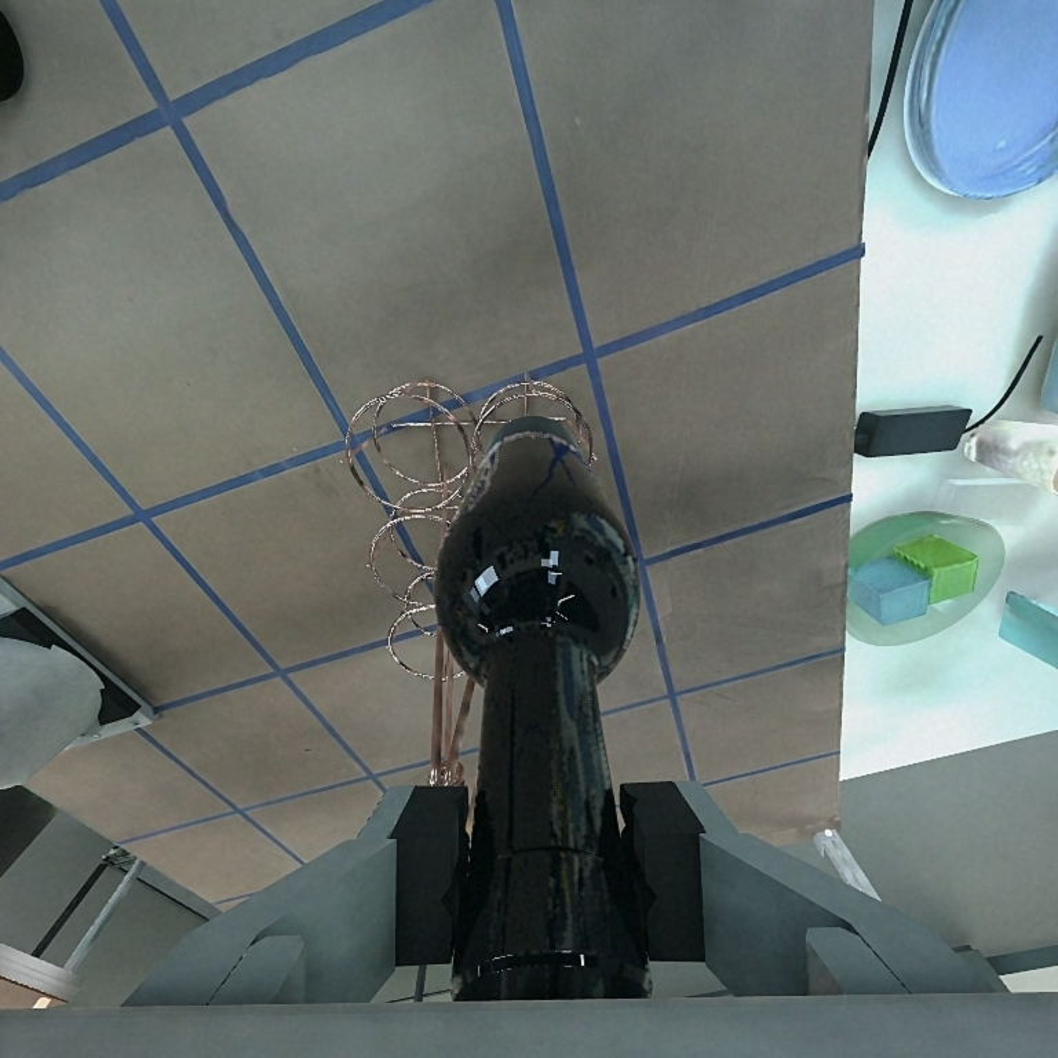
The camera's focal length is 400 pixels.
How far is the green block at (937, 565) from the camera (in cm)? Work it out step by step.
Physical size ≈ 8.8 cm
Opposite edges: (928, 534), (948, 598)
Size in the image = √((948 − 928)² + (598 − 534)²) = 67 px
Depth = focal length × physical size ÷ size in the image = 400 × 8.8 ÷ 67 = 52.5 cm
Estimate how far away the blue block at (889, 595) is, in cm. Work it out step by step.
Physical size ≈ 8.5 cm
Opposite edges: (875, 619), (907, 565)
Size in the image = √((907 − 875)² + (619 − 565)²) = 63 px
Depth = focal length × physical size ÷ size in the image = 400 × 8.5 ÷ 63 = 54.0 cm
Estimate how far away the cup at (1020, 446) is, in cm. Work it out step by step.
Physical size ≈ 6.1 cm
Opposite edges: (1009, 475), (1030, 423)
Size in the image = √((1030 − 1009)² + (475 − 423)²) = 56 px
Depth = focal length × physical size ÷ size in the image = 400 × 6.1 ÷ 56 = 43.6 cm
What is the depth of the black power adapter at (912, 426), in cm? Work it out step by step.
Physical size ≈ 5.6 cm
Opposite edges: (911, 407), (915, 454)
Size in the image = √((915 − 911)² + (454 − 407)²) = 47 px
Depth = focal length × physical size ÷ size in the image = 400 × 5.6 ÷ 47 = 47.7 cm
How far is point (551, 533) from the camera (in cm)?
11.1
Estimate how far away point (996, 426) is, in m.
0.48
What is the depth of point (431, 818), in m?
0.06
